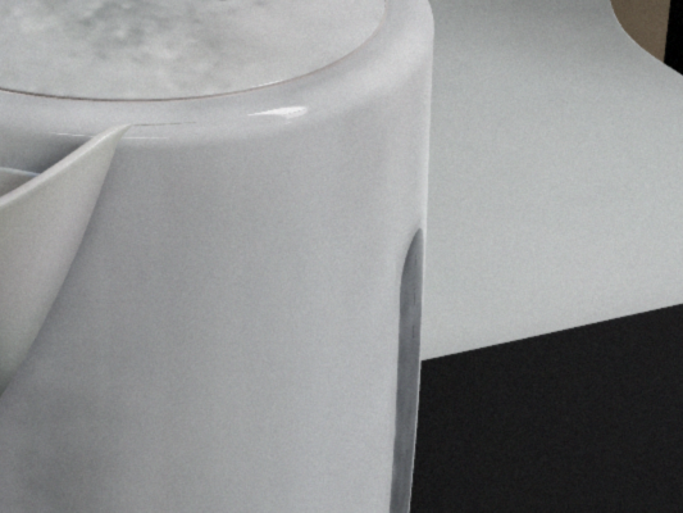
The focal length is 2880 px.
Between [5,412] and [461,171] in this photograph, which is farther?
[461,171]

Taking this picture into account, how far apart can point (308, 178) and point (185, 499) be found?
0.205ft

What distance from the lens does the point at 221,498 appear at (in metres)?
0.515

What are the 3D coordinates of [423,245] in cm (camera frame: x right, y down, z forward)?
(1.6, -0.2, 54.5)

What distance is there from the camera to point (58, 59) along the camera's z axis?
49.3 centimetres

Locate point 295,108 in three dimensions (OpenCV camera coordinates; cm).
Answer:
(-0.8, -2.5, 49.1)

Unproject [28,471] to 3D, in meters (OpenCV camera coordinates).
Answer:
(-0.055, 0.038, 0.506)

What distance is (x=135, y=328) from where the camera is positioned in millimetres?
495

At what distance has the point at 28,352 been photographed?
496 mm

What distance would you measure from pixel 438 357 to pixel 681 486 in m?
0.079

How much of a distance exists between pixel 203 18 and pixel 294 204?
0.126ft

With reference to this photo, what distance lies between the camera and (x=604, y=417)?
719mm

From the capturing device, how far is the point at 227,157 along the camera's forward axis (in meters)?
0.486

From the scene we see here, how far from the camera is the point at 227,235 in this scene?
49.3 centimetres

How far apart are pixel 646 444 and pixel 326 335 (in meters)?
0.212

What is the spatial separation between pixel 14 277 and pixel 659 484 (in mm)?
256

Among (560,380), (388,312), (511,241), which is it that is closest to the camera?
(388,312)

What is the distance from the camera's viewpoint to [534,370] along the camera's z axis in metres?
0.737

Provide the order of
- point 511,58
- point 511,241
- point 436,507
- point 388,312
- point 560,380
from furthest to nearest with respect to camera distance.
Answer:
1. point 511,58
2. point 511,241
3. point 560,380
4. point 436,507
5. point 388,312

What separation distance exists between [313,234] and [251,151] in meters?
0.023

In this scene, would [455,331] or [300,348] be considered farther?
[455,331]

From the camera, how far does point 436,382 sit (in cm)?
72.8

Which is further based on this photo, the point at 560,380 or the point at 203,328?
the point at 560,380
